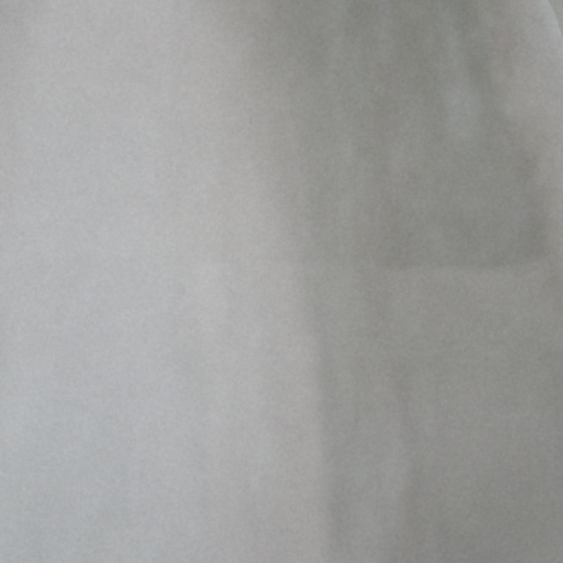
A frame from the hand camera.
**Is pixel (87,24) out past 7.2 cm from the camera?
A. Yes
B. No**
B. No

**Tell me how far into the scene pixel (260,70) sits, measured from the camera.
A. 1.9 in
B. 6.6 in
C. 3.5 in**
A. 1.9 in

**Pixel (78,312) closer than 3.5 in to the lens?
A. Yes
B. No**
A. Yes

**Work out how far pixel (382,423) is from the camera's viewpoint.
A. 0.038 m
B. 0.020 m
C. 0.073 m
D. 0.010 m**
A. 0.038 m

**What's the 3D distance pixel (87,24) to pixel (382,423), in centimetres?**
2.0 cm.

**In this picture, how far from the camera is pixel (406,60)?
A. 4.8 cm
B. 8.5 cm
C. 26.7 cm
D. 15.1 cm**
A. 4.8 cm

